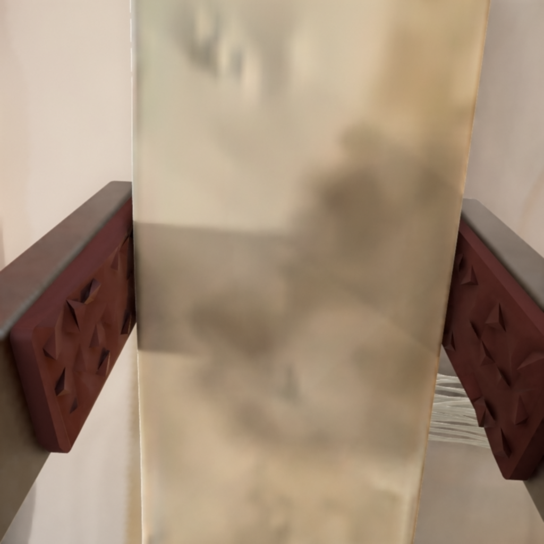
Taking depth into account, pixel (134, 313) and pixel (362, 458) are 4.0 cm apart.
Taking depth into account, pixel (402, 501) and pixel (219, 260) are 4.6 cm apart.
Taking depth into account, pixel (426, 389) and pixel (329, 539) are 2.9 cm apart.
The distance between the lens and pixel (329, 539) is 6.8 cm.
